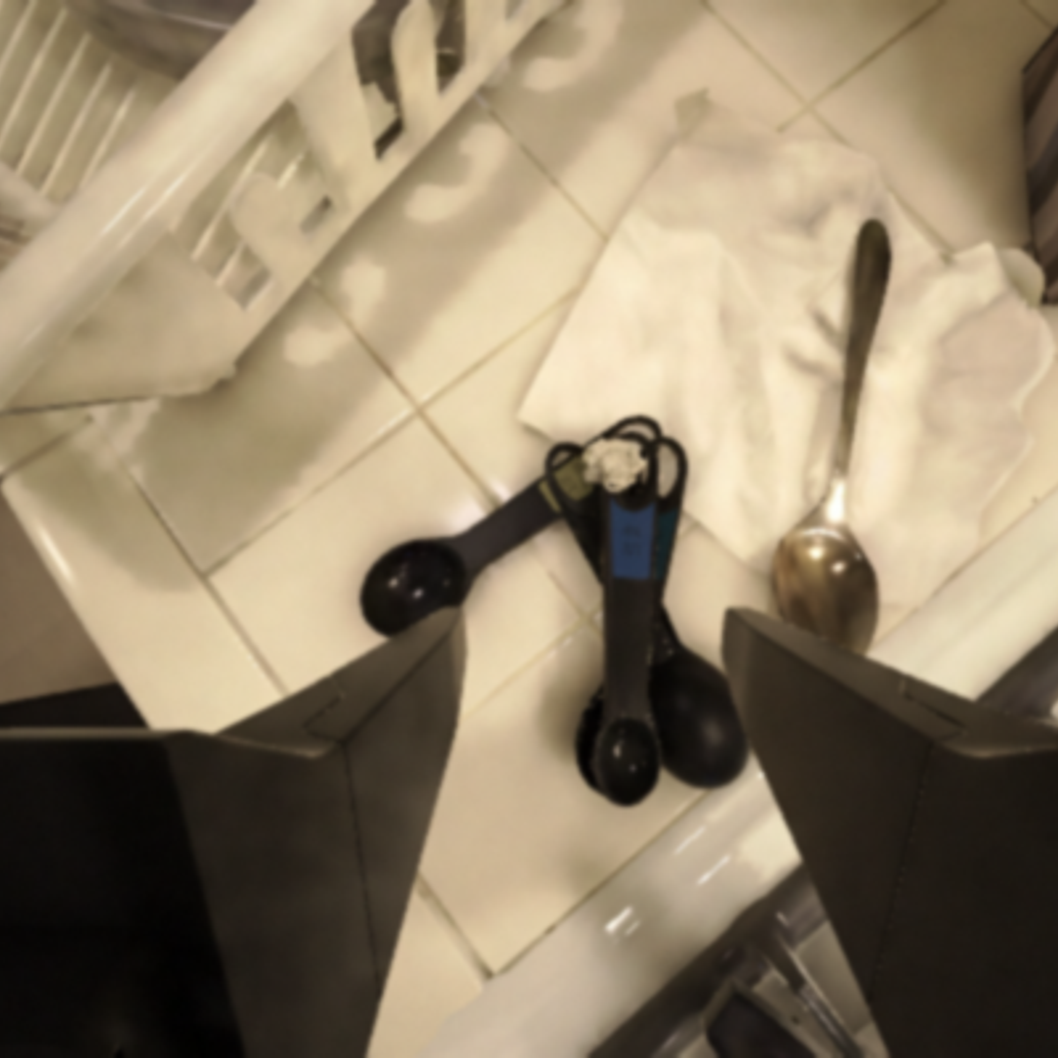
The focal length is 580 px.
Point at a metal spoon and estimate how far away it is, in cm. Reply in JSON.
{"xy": [829, 562], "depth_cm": 22.8}
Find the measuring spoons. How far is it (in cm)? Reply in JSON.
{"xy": [651, 720], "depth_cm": 20.8}
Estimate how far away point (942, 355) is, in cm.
24.1
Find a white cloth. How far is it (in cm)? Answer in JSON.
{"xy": [726, 255], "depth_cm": 24.4}
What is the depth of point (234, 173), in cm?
23.8
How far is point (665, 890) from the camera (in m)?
0.221
